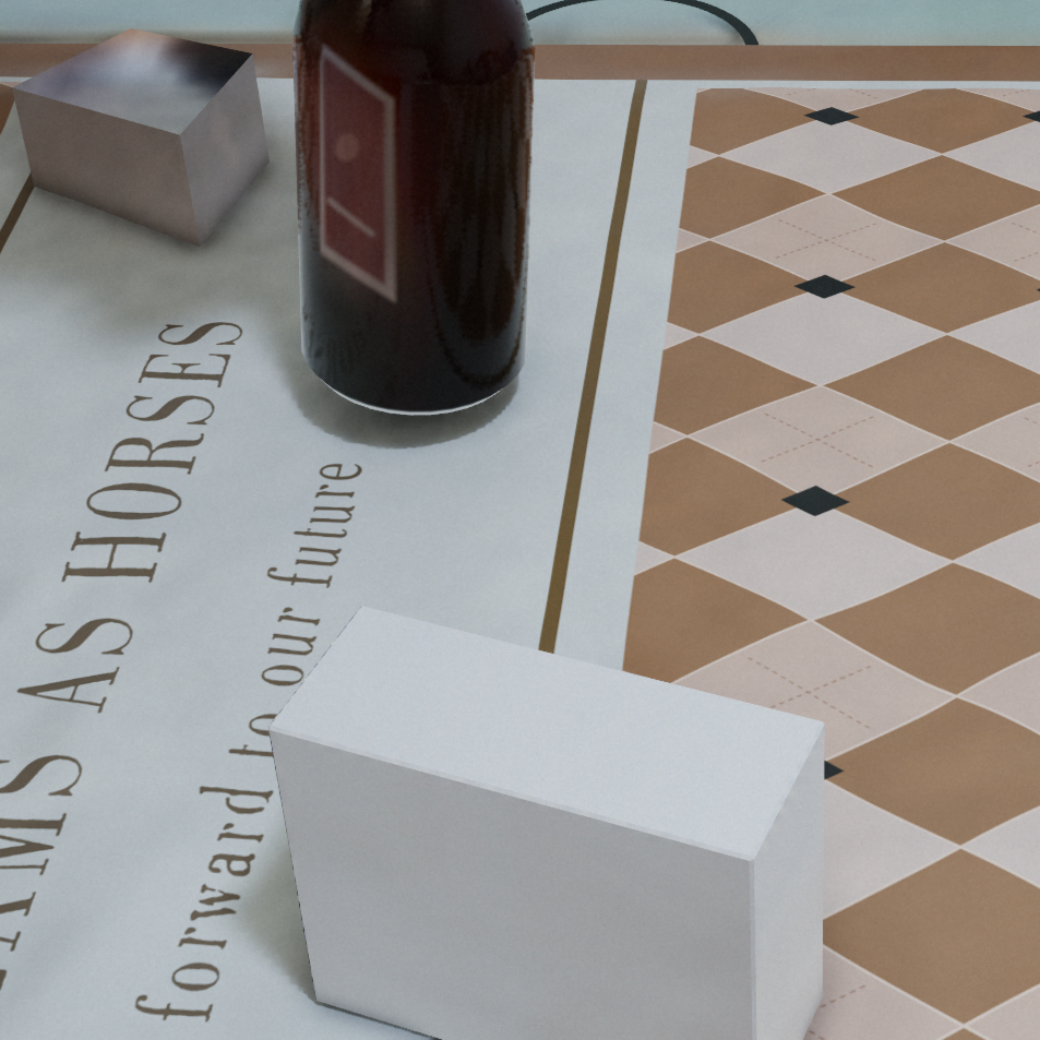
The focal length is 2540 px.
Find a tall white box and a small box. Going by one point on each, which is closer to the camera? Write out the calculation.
Tall white box: pixel (426, 857), depth ~ 59.2 cm
Small box: pixel (121, 105), depth ~ 92.6 cm
Compare the depths: 59.2 < 92.6
Closer to the camera: tall white box
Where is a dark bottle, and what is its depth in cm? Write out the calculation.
Pixel: (426, 194)
Opposite edges: (296, 203), (531, 203)
Size in pixels = 531 - 296 = 235 px
True size ~ 7.3 cm
Depth = focal length * true size / size in pixels = 2540 * 7.3 / 235 = 78.9 cm
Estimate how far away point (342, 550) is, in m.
0.791
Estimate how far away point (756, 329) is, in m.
0.876
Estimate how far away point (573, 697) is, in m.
0.590
